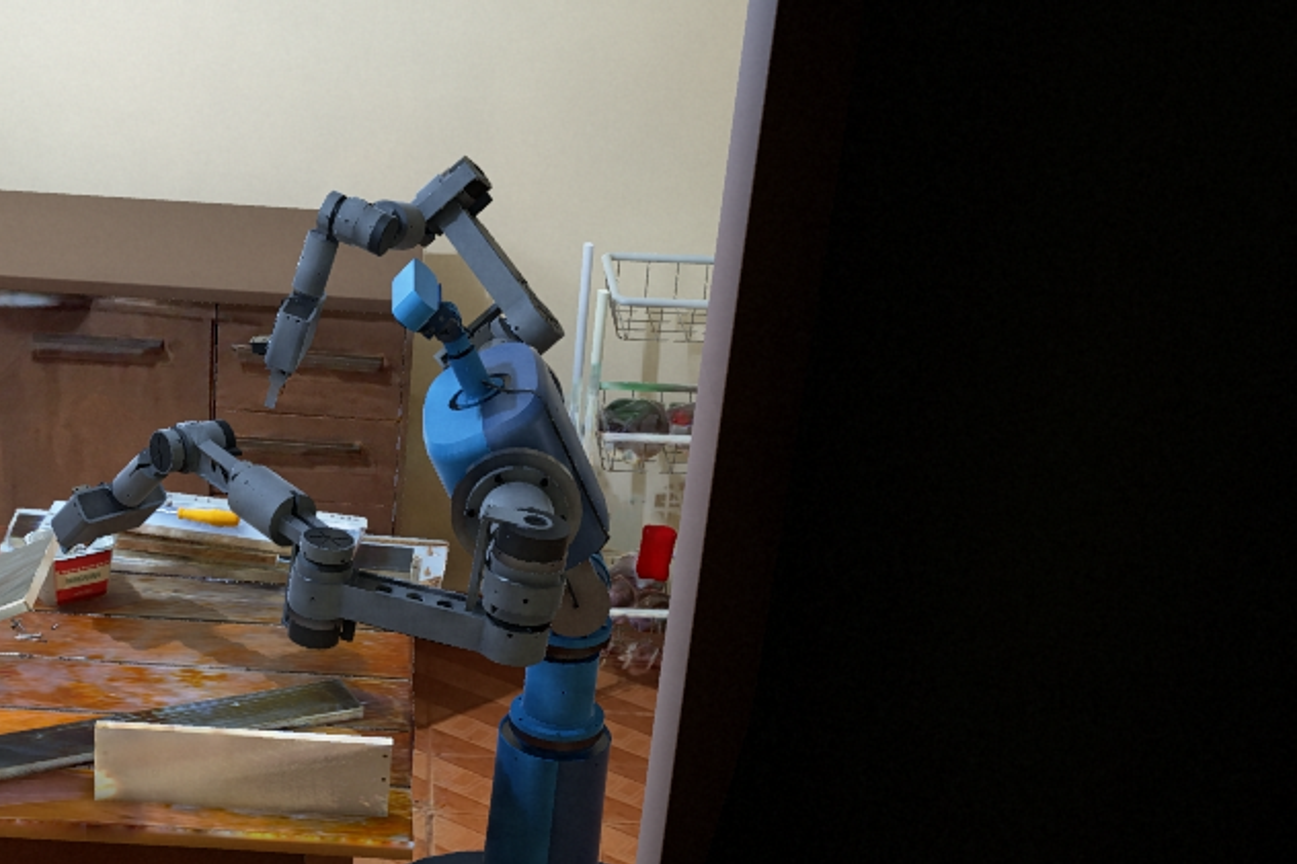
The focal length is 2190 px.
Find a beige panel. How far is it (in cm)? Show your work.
Location: (195, 766)
Endpoints: (94, 759), (389, 777)
Span in pixels = √((389 − 94)² + (777 − 759)²) = 296 px
Physical span ≈ 35.0 cm
Distance from the camera = focal length × physical span ÷ span in pixels = 2190 × 35.0 ÷ 296 = 259.0 cm
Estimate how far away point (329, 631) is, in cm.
266.7
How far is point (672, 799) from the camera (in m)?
1.48
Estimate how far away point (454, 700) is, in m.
4.50
